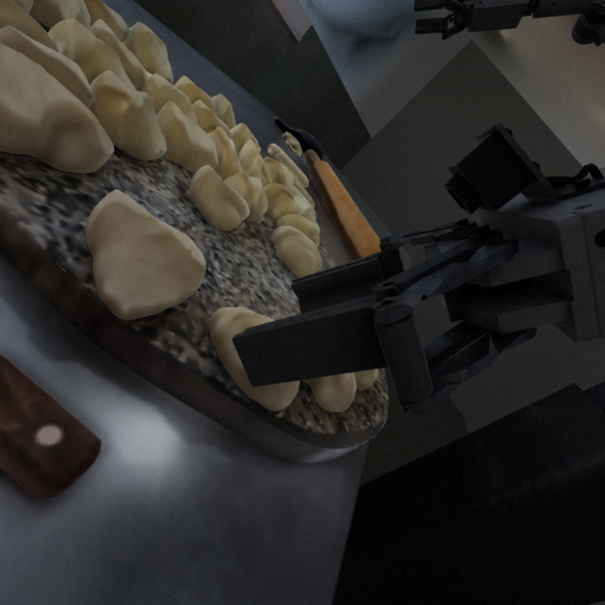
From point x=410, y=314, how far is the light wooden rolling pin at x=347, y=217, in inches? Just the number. 25.6
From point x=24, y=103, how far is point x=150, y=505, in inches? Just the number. 6.9
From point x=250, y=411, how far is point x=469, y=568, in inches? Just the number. 14.6
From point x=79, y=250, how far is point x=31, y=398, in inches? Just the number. 2.8
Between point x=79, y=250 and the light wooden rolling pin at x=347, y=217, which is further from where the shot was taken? light wooden rolling pin at x=347, y=217
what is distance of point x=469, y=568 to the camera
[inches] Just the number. 14.2
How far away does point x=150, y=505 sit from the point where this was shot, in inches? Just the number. 4.8
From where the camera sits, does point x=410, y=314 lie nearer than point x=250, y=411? Yes.
